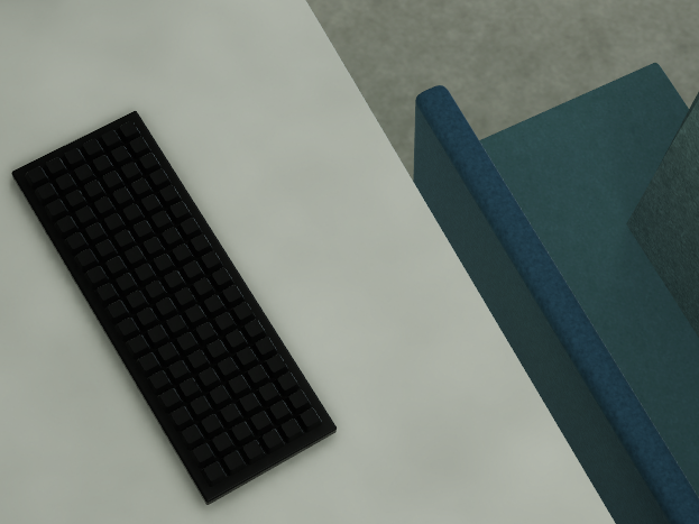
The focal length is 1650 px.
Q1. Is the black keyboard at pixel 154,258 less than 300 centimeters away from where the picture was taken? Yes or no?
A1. Yes.

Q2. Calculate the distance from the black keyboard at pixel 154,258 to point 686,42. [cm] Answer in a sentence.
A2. A straight line from the black keyboard at pixel 154,258 to point 686,42 would be 125 centimeters long.

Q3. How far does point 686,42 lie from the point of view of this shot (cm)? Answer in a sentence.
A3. In camera coordinates, point 686,42 has a depth of 247 centimeters.

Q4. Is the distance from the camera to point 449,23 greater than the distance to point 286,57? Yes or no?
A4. Yes.

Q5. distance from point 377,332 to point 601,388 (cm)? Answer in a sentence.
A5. The actual distance between point 377,332 and point 601,388 is close to 22 centimeters.

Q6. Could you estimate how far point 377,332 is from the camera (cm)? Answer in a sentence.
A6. Point 377,332 sits 148 centimeters from the camera.

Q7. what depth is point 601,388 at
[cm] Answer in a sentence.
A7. Relative to the camera, point 601,388 sits at a depth of 153 centimeters.

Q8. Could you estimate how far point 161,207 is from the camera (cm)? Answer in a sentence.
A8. The camera is separated from point 161,207 by 149 centimeters.

